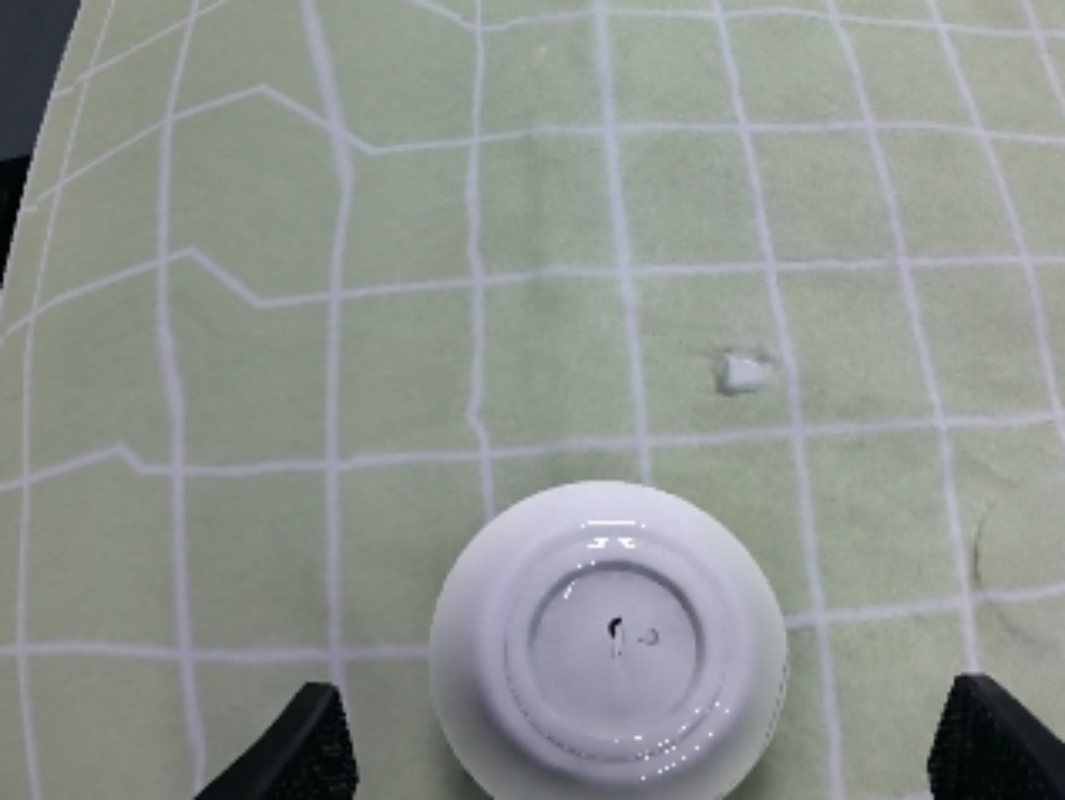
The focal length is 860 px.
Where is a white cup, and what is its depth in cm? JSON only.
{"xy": [586, 647], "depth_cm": 12.5}
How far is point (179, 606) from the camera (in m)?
0.196
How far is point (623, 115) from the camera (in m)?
0.234
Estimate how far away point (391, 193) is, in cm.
22.7
